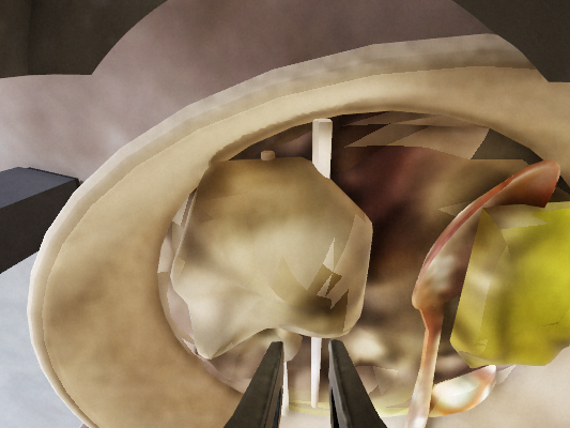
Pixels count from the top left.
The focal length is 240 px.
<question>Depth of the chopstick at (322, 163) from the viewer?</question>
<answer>2.8 inches, roughly.</answer>
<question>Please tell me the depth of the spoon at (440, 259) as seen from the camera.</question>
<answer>About 3.3 inches.</answer>
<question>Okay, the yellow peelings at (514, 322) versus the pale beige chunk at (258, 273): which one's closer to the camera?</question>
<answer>Pretty sure it's the pale beige chunk.</answer>
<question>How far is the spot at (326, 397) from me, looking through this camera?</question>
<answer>It's roughly 5.7 inches from the lens.</answer>
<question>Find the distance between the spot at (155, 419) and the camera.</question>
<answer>4.6 inches or so.</answer>
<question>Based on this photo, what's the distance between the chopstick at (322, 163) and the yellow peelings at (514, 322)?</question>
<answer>Approximately 3.5 inches.</answer>
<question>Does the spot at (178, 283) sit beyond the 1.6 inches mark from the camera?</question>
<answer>Yes.</answer>
